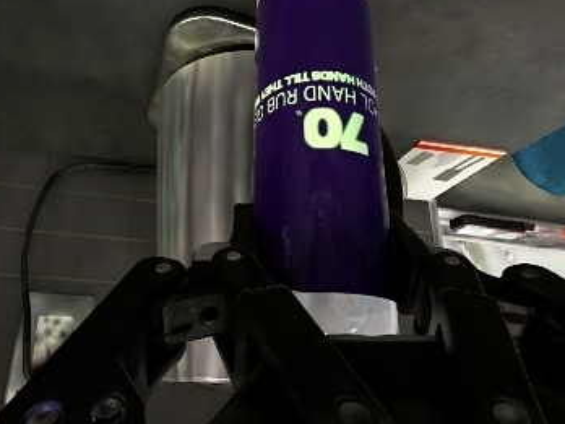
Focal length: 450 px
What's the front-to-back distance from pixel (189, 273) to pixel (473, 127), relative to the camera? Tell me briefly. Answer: Roughly 33.8 cm farther from the camera.
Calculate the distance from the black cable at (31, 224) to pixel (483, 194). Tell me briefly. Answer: I get 82.6 cm.
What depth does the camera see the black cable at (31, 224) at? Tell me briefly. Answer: Around 40.3 cm.
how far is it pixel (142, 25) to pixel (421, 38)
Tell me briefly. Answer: I'd say 20.2 cm.
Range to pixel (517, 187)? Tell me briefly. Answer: Estimated at 97.3 cm.
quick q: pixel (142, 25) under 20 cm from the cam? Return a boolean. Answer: false
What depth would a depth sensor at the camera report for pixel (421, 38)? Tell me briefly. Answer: Its depth is about 33.4 cm.
